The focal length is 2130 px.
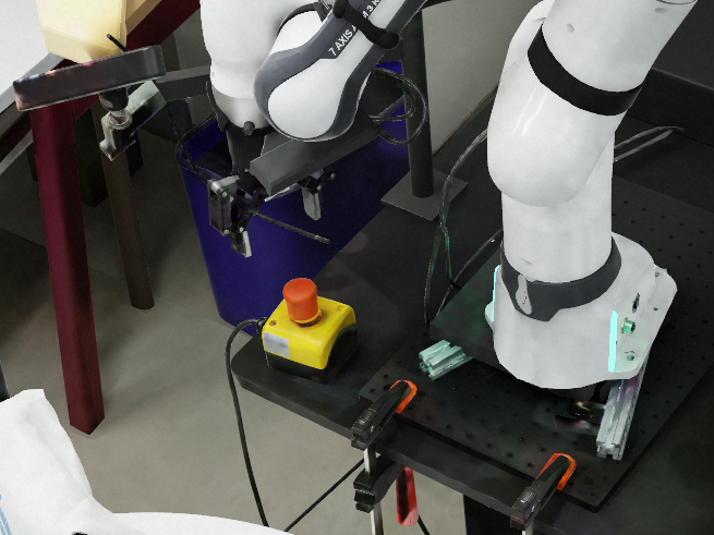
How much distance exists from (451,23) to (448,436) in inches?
64.67

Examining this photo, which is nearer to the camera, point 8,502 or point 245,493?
point 8,502

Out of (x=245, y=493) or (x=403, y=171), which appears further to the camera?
(x=403, y=171)

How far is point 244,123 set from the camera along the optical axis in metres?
2.112

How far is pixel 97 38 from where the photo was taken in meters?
2.939

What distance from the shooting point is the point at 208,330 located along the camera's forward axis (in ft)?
11.876

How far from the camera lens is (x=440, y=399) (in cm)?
229.3

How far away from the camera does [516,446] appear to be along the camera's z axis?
87.98 inches

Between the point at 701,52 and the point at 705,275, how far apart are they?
1.056ft

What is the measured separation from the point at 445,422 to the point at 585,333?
0.608 ft

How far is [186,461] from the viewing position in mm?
3408

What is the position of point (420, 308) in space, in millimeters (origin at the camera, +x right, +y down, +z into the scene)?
(72, 47, 2415)

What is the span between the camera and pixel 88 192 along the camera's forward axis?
384.8 cm

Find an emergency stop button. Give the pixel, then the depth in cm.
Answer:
[306,295], 229.7 cm

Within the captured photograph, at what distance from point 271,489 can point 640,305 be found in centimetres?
119.3

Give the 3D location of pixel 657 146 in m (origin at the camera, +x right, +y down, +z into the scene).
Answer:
(0.367, -0.148, 2.591)

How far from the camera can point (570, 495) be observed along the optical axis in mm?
2180

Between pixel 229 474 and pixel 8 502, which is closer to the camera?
pixel 8 502
